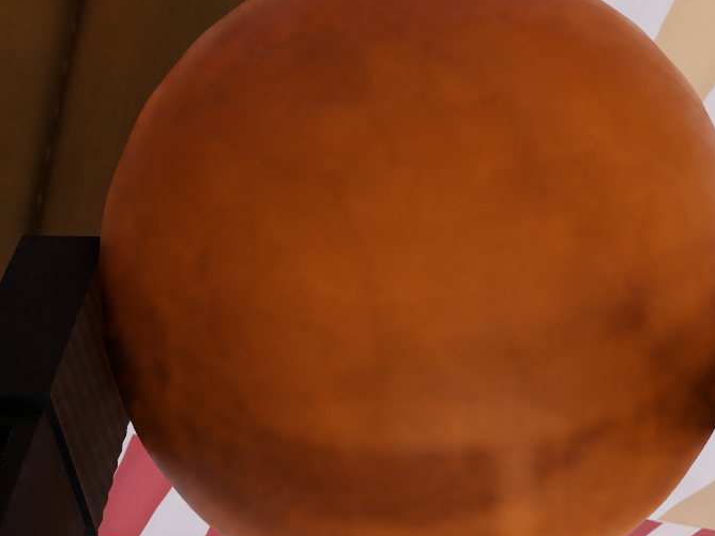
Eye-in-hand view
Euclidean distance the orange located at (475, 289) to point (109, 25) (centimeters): 21.7
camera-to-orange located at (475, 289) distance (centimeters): 7.3
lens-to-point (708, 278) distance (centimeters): 8.1
